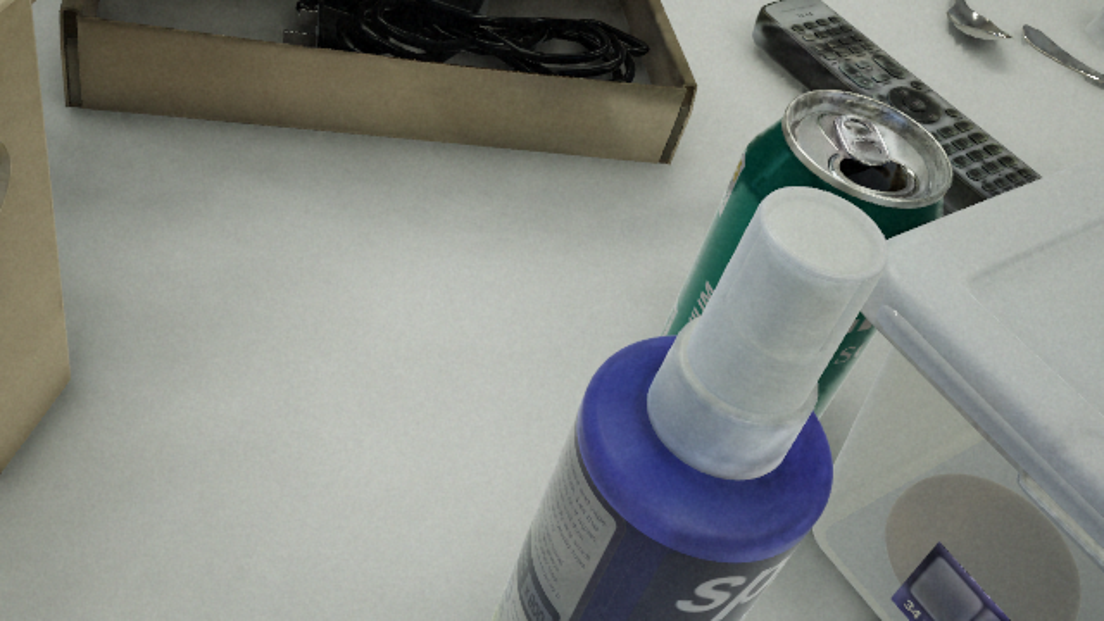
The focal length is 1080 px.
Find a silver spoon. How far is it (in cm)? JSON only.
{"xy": [968, 25], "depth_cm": 68.4}
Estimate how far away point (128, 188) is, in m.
0.409
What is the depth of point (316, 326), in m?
0.384
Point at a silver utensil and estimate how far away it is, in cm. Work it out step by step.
Location: (1056, 50)
Opposite edges: (1021, 28), (1095, 80)
Apparent size = √((1095 − 1021)² + (80 − 28)²) = 90 px
Real size ≈ 5.7 cm
Distance = focal length × real size / apparent size = 1080 × 5.7 / 90 = 68.4 cm
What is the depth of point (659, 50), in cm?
50.4
